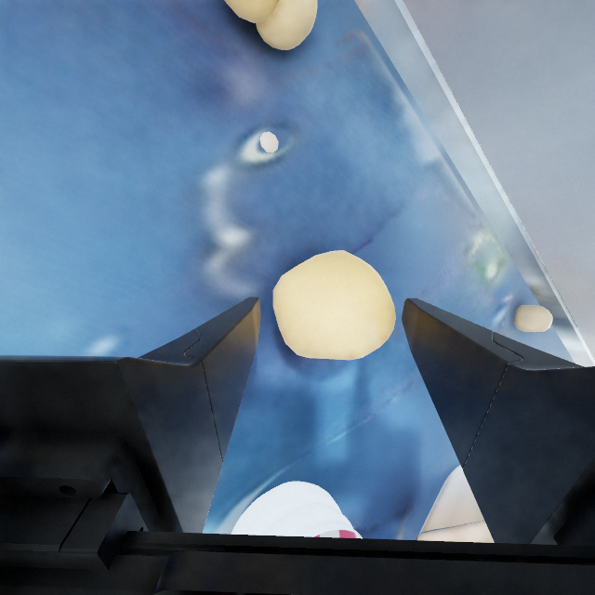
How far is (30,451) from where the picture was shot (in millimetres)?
43

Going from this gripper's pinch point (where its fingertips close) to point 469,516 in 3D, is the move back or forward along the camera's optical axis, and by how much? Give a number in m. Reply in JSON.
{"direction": "forward", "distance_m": 0.067}

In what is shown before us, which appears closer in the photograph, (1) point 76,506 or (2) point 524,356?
(1) point 76,506

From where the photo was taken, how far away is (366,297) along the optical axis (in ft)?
0.32

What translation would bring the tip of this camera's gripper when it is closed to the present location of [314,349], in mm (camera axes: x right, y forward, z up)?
(-7, -9, -14)

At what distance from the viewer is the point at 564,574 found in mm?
28

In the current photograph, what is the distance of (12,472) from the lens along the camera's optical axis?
0.04m

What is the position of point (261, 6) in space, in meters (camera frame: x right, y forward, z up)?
(-0.013, 0.099, 0.103)

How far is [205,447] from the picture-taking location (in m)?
0.07

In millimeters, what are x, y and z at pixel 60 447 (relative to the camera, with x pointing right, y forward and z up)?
(-37, 43, -23)

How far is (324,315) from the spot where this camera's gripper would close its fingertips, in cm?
1.7

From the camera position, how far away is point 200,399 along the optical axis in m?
0.06

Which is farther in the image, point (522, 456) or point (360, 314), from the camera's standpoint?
point (360, 314)

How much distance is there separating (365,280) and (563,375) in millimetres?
59

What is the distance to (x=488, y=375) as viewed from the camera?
0.07 metres

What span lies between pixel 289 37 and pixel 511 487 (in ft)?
0.53

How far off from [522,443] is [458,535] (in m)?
0.17

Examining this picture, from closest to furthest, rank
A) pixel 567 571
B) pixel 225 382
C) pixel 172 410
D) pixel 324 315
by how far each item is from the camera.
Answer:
pixel 567 571 < pixel 172 410 < pixel 225 382 < pixel 324 315

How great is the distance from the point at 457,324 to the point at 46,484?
0.310 ft

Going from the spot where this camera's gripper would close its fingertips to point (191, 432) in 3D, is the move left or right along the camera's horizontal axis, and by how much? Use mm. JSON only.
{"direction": "left", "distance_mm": 37}

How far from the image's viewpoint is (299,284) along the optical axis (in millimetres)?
108

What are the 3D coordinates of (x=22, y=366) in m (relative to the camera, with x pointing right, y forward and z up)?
(-0.039, 0.039, -0.010)

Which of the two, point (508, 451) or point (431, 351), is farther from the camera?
point (431, 351)

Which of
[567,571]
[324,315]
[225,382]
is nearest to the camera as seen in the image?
[567,571]

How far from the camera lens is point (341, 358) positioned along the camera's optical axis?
10.4cm
